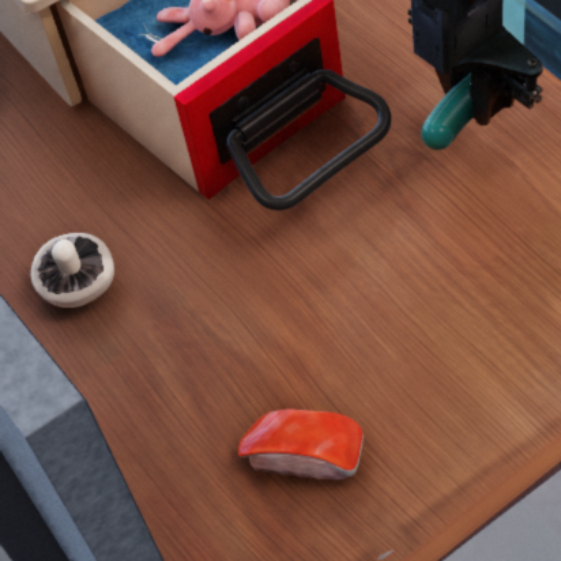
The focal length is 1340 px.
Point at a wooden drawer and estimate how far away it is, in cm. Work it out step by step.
Pixel: (262, 83)
Edges: (125, 130), (336, 17)
Apparent size = √((336 - 125)² + (130 - 17)²) = 239 px
Physical size ≈ 15.2 cm
Distance = focal length · physical size / apparent size = 1340 · 15.2 / 239 = 85.2 cm
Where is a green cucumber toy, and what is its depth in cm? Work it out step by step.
Pixel: (447, 130)
Edges: (438, 102), (466, 125)
Apparent size = √((466 - 438)² + (125 - 102)²) = 36 px
Physical size ≈ 2.1 cm
Distance = focal length · physical size / apparent size = 1340 · 2.1 / 36 = 78.2 cm
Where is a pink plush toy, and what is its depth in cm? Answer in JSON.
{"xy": [203, 11], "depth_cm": 78.8}
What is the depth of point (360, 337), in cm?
75.4
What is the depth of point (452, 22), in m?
0.71
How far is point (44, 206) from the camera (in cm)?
81.5
